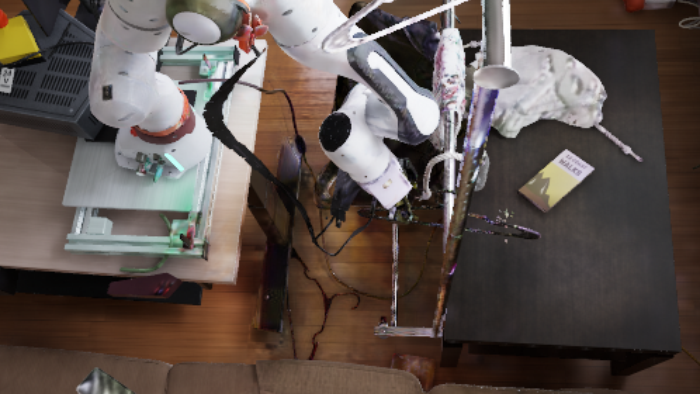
1. The yellow book located at (553, 192): how much farther than the black hanger located at (530, 235)? Measure in meters. Reply in plain English.
Estimated 0.24 m.
2. If I'm looking through this camera, how far away is point (332, 228)? Measure in meters. Reply in plain English.
That's 2.28 m.
3. Camera distance of the clothes rack located at (487, 93)? Measure in meters. Reply in plain English.
That's 0.66 m.
4. depth from camera for the white rope located at (428, 170)
Measure in meters. Reply in plain English.
Roughly 1.44 m from the viewpoint.
5. How far is the clothes rack located at (487, 93) away from the yellow book located at (553, 192)? Measure in meters. Reply in plain English.
Estimated: 1.17 m.
6. How far does the black hanger located at (530, 235) sit from point (354, 113)? Measure in meters. Reply in plain English.
Close to 0.55 m.
7. Give me the depth of point (533, 26). Measure in meters. Reply in plain English.
It's 2.49 m away.
8. I'd like to know which is nearer the camera: point (127, 135) or point (539, 207). Reply in plain English.
Looks like point (127, 135).
